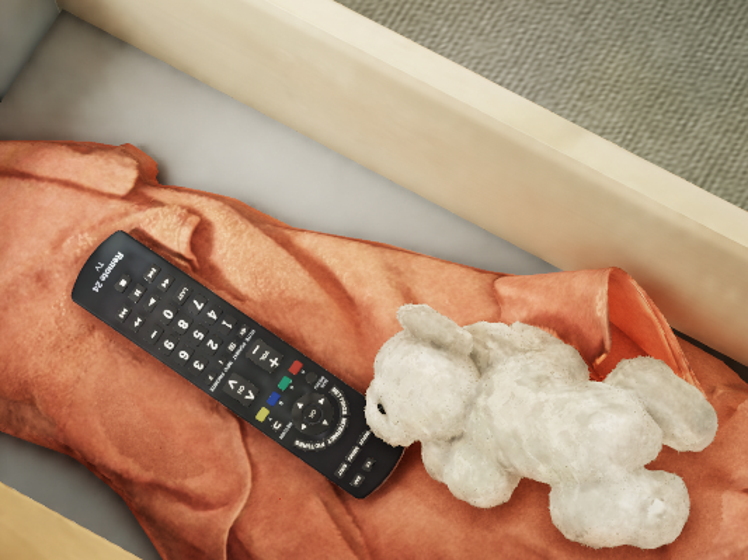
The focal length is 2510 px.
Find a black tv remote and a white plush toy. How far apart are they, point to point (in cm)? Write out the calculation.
Black tv remote: at (334, 437), depth ≈ 140.1 cm
White plush toy: at (473, 425), depth ≈ 135.3 cm
Difference in the image plane ≈ 7.8 cm
Depth difference = 140.1 - 135.3 = 4.8 cm
Straight-line distance = √(difference in the image plane² + depth difference²) = √(7.8² + 4.8²) = 9.2 cm
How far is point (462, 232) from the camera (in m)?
1.475
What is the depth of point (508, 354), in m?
1.369
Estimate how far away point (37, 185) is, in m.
1.455
